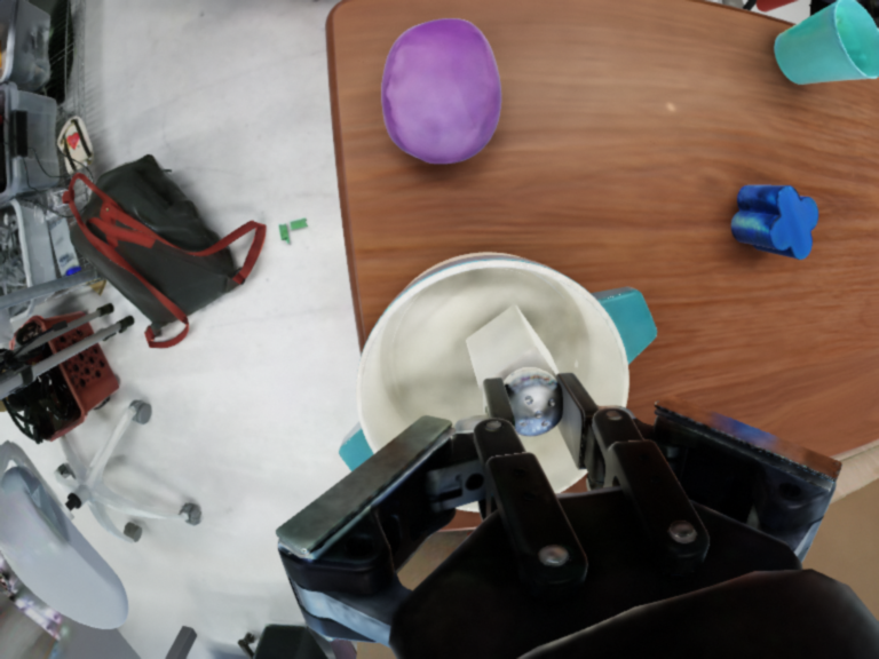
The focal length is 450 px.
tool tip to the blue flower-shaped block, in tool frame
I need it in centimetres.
right by 15 cm, up by 8 cm and forward by 4 cm
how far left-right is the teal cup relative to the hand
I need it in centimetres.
right by 18 cm
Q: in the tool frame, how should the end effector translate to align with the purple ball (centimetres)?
left by 3 cm and up by 12 cm
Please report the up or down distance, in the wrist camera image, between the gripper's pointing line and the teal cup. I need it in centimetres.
up by 18 cm
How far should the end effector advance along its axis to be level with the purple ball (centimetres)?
2 cm
